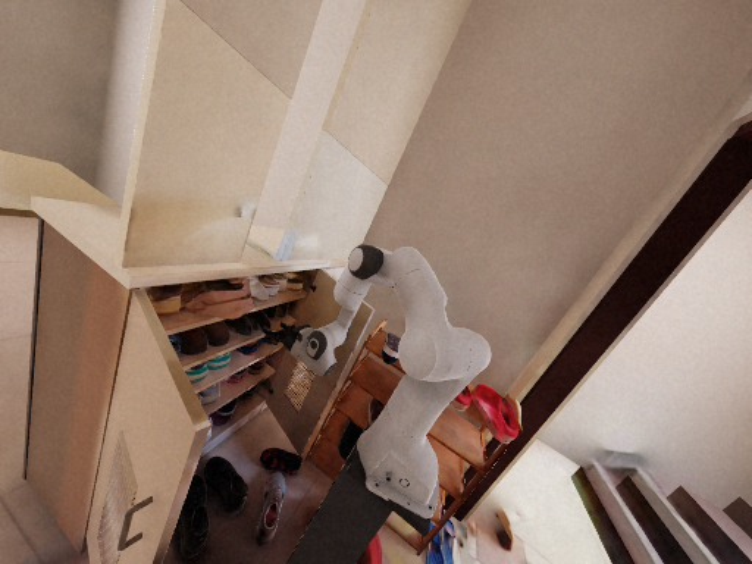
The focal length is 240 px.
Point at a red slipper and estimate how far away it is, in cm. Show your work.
Pixel: (491, 410)
Edges: (484, 418), (509, 405)
Size in the image = √((509 − 484)² + (418 − 405)²) = 28 px
Actual size ≈ 11.2 cm
Distance from the camera = focal length × actual size / size in the image = 240 × 11.2 / 28 = 96.0 cm
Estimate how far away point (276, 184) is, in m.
1.67
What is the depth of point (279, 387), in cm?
130.5
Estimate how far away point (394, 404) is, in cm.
54.4
